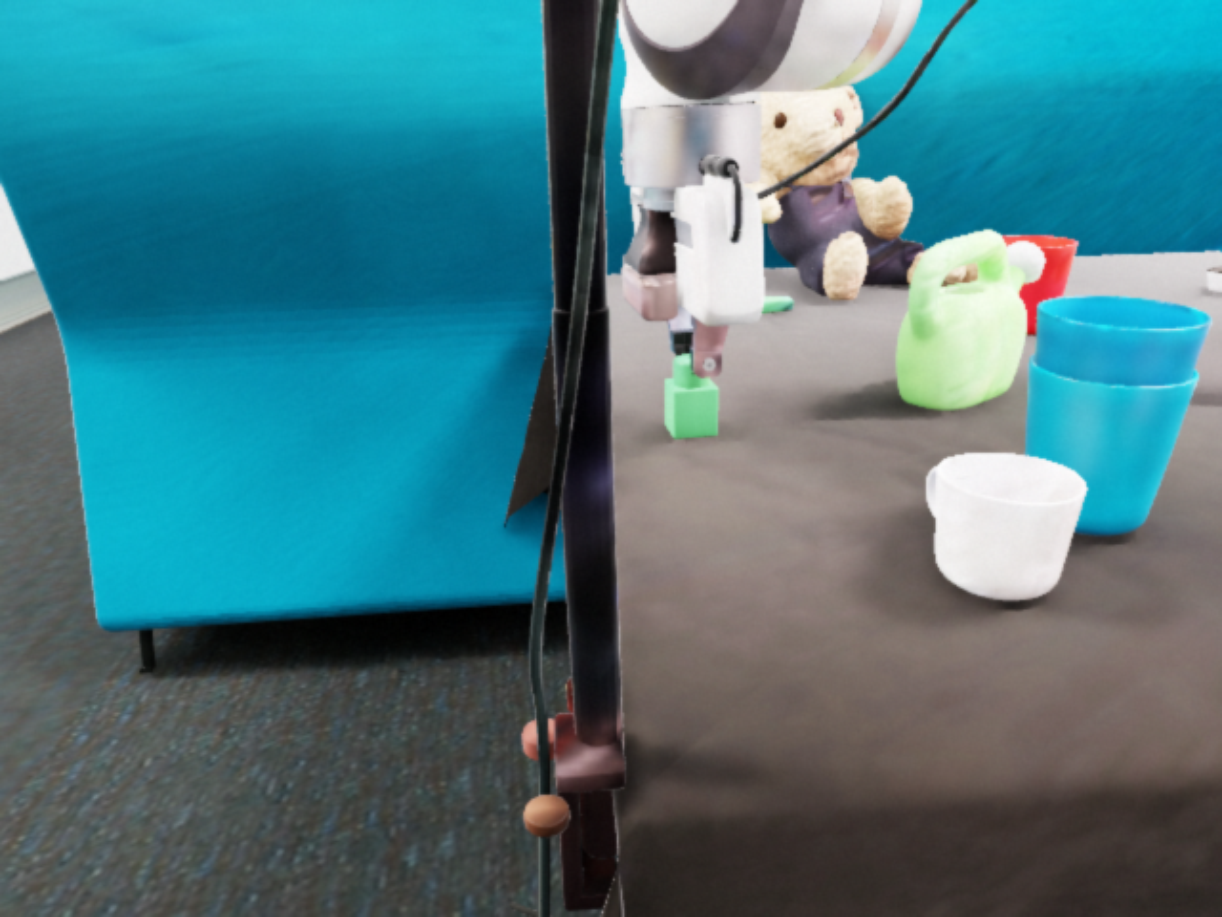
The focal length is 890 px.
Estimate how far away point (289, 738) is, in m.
1.190
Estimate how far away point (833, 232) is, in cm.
105.8
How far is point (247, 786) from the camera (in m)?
1.108
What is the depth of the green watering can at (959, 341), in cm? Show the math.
Actual size ≈ 13.4 cm
Edge pixels: (942, 410), (988, 231)
Size in the image = √((988 − 942)² + (410 − 231)²) = 185 px
Distance from the camera = focal length × actual size / size in the image = 890 × 13.4 / 185 = 64.5 cm
